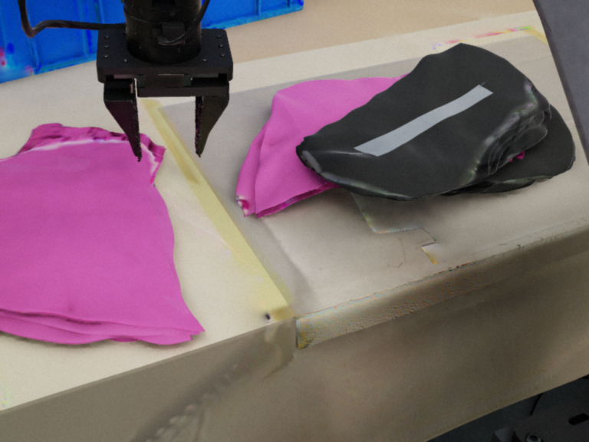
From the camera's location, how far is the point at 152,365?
0.53 m

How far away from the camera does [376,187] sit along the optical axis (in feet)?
2.10

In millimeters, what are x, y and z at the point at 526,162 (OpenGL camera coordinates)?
(225, 57, -722)

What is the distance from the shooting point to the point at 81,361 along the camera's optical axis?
1.738 ft

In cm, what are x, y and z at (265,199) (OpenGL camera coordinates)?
(-2.6, 1.9, -67.8)

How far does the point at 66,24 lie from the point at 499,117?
0.41 m

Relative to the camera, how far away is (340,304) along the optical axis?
586mm

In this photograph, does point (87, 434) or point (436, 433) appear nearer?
point (87, 434)

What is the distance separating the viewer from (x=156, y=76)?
22.01 inches

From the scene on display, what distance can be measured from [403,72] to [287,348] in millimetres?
456

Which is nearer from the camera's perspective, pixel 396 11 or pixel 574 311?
pixel 574 311

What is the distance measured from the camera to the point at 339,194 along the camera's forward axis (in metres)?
0.70

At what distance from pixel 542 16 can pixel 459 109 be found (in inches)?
15.01

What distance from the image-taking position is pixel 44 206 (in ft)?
2.12

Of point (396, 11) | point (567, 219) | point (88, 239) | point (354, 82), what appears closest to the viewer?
point (88, 239)

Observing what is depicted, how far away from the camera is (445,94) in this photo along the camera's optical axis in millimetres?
772

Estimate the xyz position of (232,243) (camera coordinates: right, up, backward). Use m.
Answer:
(-0.053, -0.019, -0.640)

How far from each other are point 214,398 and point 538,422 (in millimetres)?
241

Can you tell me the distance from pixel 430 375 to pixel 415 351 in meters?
0.05

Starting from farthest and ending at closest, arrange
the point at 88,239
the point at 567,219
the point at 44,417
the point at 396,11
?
1. the point at 396,11
2. the point at 567,219
3. the point at 88,239
4. the point at 44,417

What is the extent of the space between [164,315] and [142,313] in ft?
0.06

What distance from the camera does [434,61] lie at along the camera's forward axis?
2.644 ft

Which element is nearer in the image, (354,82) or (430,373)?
(430,373)
